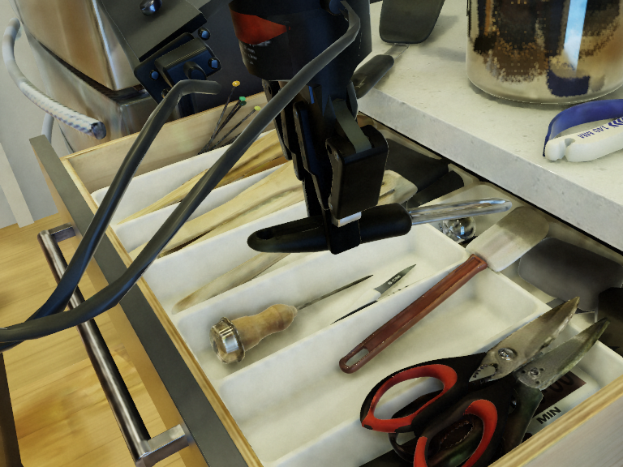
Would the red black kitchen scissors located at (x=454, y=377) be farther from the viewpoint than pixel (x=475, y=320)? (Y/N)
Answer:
N
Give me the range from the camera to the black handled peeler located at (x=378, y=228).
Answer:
42.2 cm or so.
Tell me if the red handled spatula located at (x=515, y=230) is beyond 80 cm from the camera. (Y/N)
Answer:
N
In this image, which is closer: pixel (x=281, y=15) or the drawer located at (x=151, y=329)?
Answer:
Pixel (x=281, y=15), I think.
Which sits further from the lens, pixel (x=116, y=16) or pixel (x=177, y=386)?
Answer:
Looks like pixel (x=177, y=386).
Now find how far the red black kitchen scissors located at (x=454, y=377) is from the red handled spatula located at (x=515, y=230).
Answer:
18.5 cm or so.
